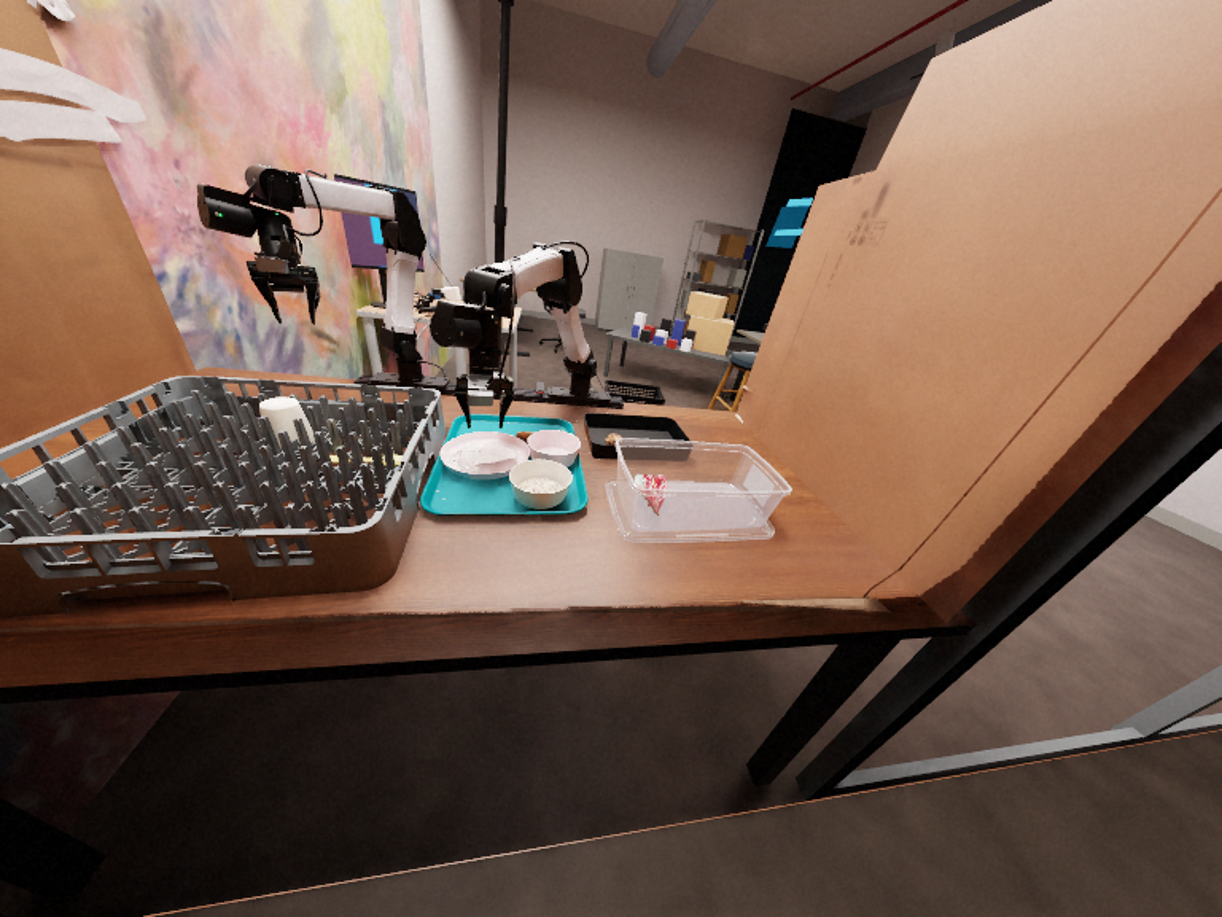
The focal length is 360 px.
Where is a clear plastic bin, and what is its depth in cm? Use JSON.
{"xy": [692, 473], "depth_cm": 81.7}
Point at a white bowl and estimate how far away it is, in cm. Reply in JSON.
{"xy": [557, 472], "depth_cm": 74.1}
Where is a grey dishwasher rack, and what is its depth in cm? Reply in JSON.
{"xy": [234, 567], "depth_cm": 42.9}
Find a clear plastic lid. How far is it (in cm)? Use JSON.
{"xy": [751, 534], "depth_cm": 70.0}
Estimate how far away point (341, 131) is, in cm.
159.9
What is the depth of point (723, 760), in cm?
101.8
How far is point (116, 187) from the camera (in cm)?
77.8
